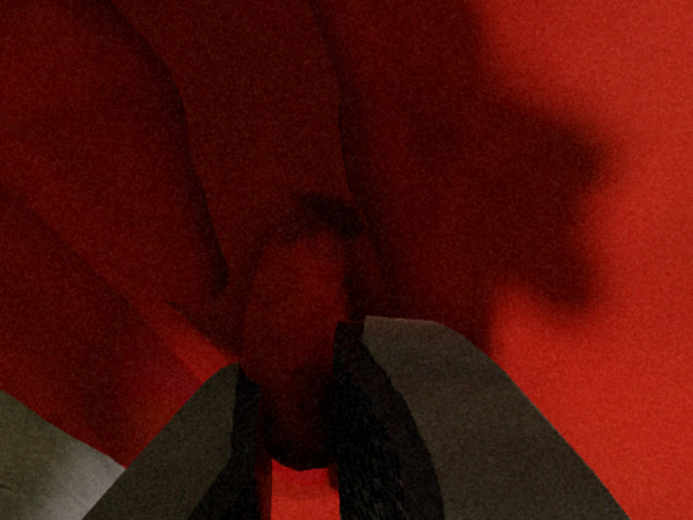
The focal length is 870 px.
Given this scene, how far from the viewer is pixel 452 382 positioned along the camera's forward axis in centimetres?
6.7

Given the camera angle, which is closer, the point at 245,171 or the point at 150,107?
the point at 245,171

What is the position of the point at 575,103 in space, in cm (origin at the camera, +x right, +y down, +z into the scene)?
(2.5, -1.7, 9.6)

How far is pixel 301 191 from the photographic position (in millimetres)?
88

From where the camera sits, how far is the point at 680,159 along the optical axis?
98 mm

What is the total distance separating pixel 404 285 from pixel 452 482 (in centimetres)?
5.4

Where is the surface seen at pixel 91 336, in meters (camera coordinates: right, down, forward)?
(-0.050, 0.015, 0.173)

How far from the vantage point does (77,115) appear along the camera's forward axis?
11.2 centimetres

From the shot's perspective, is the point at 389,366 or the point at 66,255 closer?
the point at 389,366

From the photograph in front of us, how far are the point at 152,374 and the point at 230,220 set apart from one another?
4.1 centimetres

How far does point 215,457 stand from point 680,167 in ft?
0.197

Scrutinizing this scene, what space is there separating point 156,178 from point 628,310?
0.204 ft

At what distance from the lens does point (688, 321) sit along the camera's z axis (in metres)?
0.106

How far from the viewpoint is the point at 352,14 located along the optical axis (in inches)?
4.02

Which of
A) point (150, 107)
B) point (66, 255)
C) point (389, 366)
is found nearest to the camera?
point (389, 366)

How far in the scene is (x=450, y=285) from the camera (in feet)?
0.366

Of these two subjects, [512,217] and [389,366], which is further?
[512,217]

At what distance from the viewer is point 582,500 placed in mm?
60

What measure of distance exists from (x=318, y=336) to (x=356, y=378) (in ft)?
0.073

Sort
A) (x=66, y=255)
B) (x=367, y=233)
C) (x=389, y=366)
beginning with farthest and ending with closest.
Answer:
1. (x=66, y=255)
2. (x=367, y=233)
3. (x=389, y=366)

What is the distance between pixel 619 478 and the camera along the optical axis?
0.122 meters

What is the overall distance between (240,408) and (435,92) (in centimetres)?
4.4

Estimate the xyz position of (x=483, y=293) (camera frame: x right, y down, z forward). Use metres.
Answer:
(0.018, 0.004, 0.111)
